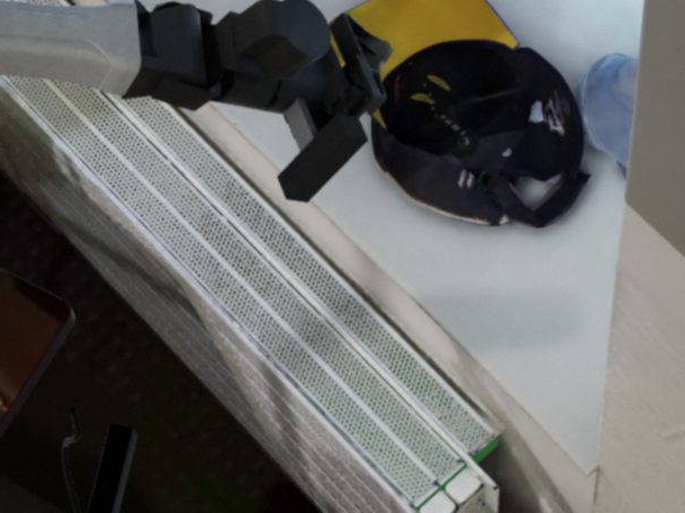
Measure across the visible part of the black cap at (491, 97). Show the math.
Actual span ≈ 19.1 cm
Edges: (371, 123), (566, 82)
Span in pixels = sqrt((566 - 371)^2 + (123 - 82)^2) = 199 px
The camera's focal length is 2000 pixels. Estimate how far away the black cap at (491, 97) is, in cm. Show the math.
Distance from the camera = focal length * actual span / span in pixels = 2000 * 19.1 / 199 = 192.0 cm
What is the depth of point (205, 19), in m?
1.716
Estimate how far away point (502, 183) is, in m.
1.865
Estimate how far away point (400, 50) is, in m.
1.931
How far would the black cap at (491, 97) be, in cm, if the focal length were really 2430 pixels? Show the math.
Distance from the camera = focal length * actual span / span in pixels = 2430 * 19.1 / 199 = 233.2 cm
